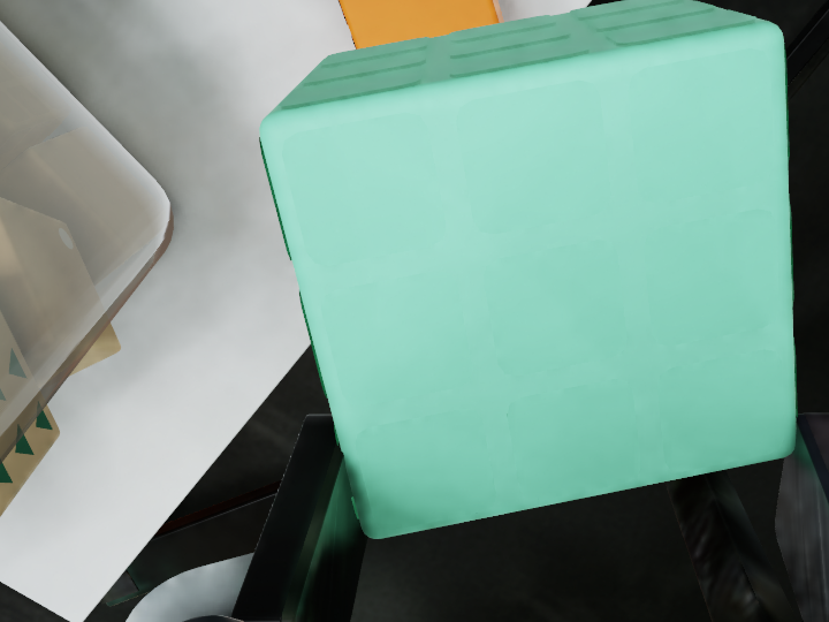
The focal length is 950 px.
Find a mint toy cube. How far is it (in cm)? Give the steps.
Pixel: (633, 183)
Edge pixels: (301, 307), (790, 209)
Apparent size = √((790 − 301)² + (307 − 209)²) = 499 px
True size ≈ 5.9 cm
Depth = focal length × true size ÷ apparent size = 950 × 5.9 ÷ 499 = 11.2 cm
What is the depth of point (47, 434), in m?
0.29
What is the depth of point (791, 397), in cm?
12.4
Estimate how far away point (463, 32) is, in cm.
14.7
